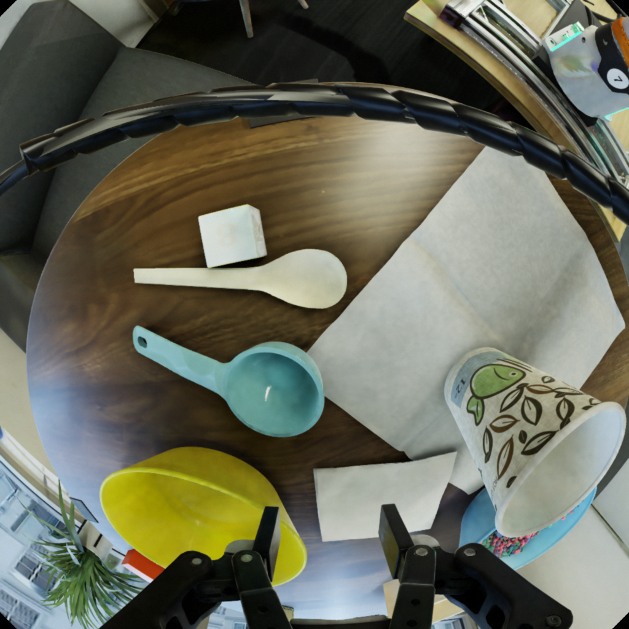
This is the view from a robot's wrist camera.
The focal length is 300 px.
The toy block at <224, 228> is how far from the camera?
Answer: 14.9 centimeters.
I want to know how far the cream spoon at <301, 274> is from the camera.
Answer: 18.2 centimeters.
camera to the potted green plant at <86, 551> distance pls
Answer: 42.4 centimeters.
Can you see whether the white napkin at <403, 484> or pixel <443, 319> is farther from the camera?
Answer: The white napkin at <403, 484>.
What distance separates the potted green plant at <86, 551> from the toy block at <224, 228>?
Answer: 88.4 centimeters.
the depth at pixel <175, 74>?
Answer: 67.4 centimeters.
